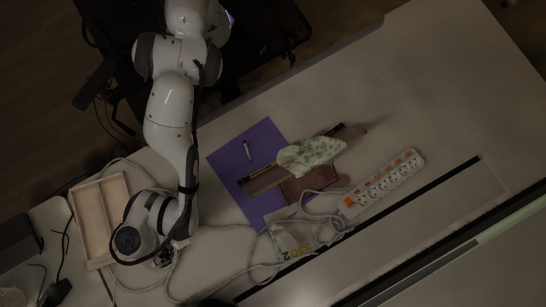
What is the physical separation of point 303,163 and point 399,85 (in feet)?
1.768

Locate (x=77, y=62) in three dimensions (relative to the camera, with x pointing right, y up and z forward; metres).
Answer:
(-1.026, 0.479, 2.615)

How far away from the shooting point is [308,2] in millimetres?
2634

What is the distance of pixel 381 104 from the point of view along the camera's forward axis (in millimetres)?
1711

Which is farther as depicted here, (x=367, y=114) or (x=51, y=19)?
(x=51, y=19)

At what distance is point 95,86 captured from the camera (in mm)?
1436

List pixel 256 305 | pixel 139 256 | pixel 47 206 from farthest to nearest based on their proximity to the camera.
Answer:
pixel 47 206, pixel 256 305, pixel 139 256

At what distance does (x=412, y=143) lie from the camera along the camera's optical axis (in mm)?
1670

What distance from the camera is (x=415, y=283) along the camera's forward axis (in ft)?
3.850

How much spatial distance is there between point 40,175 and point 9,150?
220 millimetres

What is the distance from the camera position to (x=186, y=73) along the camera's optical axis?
3.931 ft

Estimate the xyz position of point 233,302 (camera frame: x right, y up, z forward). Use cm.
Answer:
(-12.4, -46.8, 157.0)

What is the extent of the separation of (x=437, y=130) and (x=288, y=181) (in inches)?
20.83

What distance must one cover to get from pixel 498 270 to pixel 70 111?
2079mm

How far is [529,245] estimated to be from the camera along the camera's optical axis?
156.7 cm

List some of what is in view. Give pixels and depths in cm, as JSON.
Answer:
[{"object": "white power strip", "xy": [404, 167], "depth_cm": 162.8}, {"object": "white packet", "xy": [299, 239], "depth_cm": 160.3}, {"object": "towel", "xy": [301, 162], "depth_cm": 142.0}, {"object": "brown wooden stand", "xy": [313, 181], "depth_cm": 165.0}]

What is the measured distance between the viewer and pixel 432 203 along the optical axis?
1.615 meters

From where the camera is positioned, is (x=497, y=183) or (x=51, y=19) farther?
(x=51, y=19)
